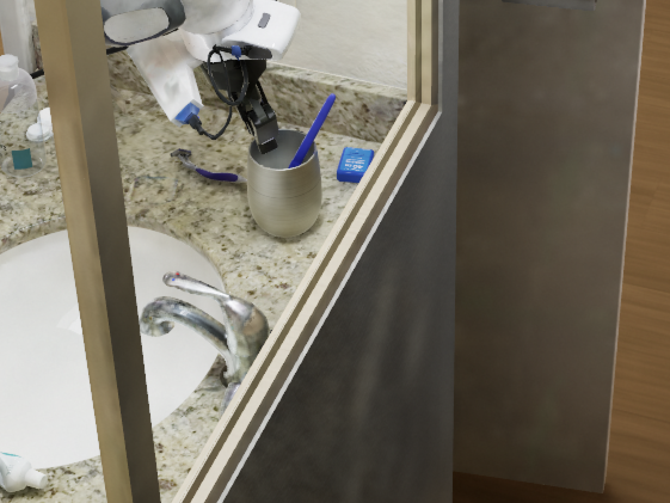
Input: depth of the toothbrush at (294,164)
In feet, please. Round it. Just the number.
Output: 8
Input: closer one? the spot at (43,446) / the spot at (573,501)
Output: spot at (43,446)
Input: Can you tell how far the faucet at (245,342) is from the camera in feet? Round it. Just the number.
Output: 7
Input: How far is the clear bottle at (18,105) from where the picture was taken in feet? Round it. Just the number.
Output: 8
Input: Could you work out the distance between the toothbrush at (294,164) and the clear bottle at (18,105) in feet? Round it. Just the number.
Output: 1
Input: Could you work out the distance between the spot at (573,501) and the faucet at (245,342) in feet? Round it. Just the number.
Output: 4
Input: Measure the straight-line distance from the spot at (436,96) to the spot at (43,446). In feet, please. Round it. Just the number.
Output: 2
Input: What is the depth value of the spot at (506,261) in feet? Round it. Just the number.
Output: 10
